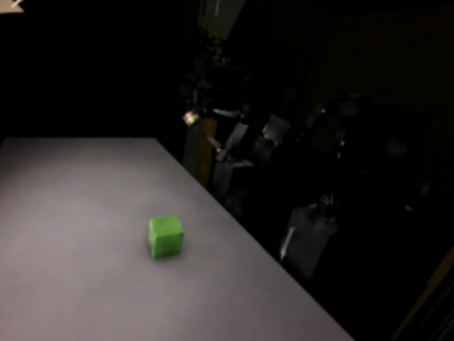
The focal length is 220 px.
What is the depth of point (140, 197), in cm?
66.7
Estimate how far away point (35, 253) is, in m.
0.43
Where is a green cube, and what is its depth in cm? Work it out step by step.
Pixel: (162, 244)
Opposite edges: (163, 216), (168, 255)
Size in the image = √((168 - 163)² + (255 - 216)²) = 39 px
True size ≈ 8.3 cm
Depth = focal length · true size / size in the image = 220 · 8.3 / 39 = 46.8 cm
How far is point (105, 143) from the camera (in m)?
1.02
